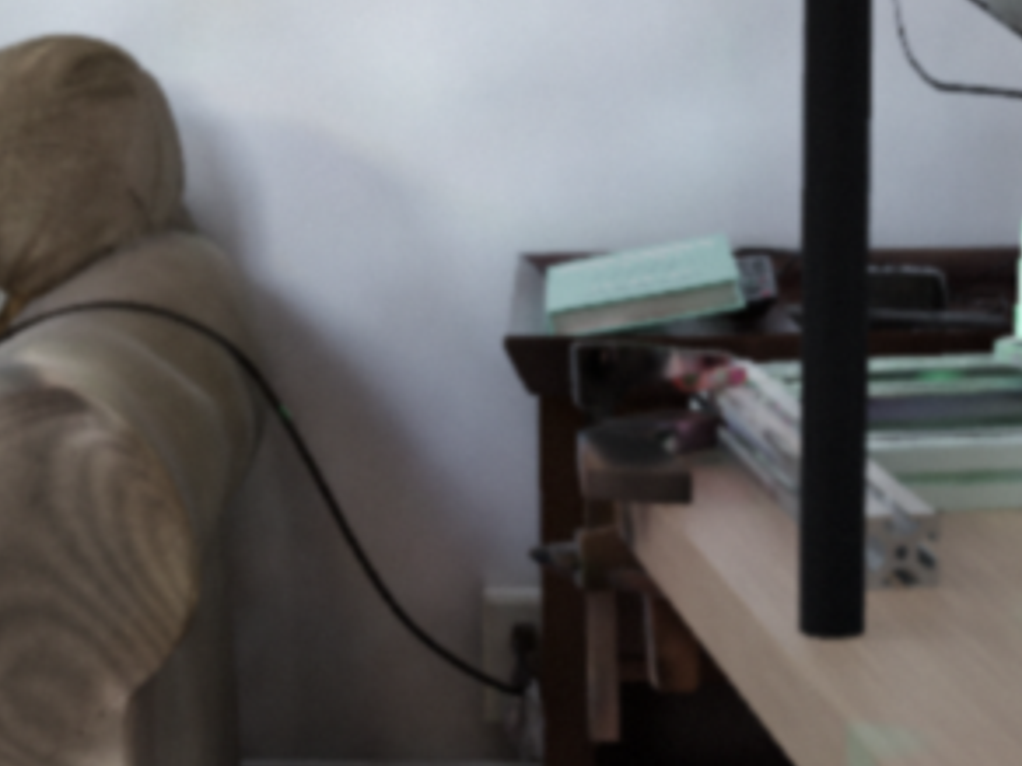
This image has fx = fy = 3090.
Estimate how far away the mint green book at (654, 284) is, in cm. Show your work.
Physical size ≈ 15.9 cm
Opposite edges: (546, 304), (737, 269)
Apparent size = √((737 − 546)² + (304 − 269)²) = 194 px
Depth = focal length × physical size / apparent size = 3090 × 15.9 / 194 = 253.3 cm
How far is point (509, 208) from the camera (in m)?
2.829
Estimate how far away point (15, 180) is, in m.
2.546
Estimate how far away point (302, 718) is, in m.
2.961
